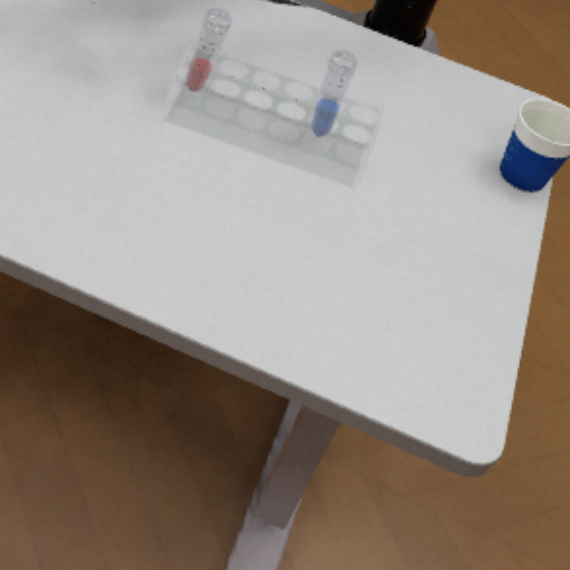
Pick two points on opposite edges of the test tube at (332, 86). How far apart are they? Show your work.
Real span ≈ 6.6 cm
Edge pixels: (324, 108), (347, 50)
Span in the image = √((347 − 324)² + (108 − 50)²) = 62 px
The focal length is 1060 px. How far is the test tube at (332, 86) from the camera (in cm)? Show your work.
Depth = focal length × real span ÷ span in the image = 1060 × 6.6 ÷ 62 = 112.8 cm
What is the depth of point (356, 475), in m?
1.693
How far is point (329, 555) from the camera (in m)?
1.585
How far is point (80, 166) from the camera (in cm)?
110.0
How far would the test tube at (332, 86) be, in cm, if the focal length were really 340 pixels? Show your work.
Depth = focal length × real span ÷ span in the image = 340 × 6.6 ÷ 62 = 36.2 cm
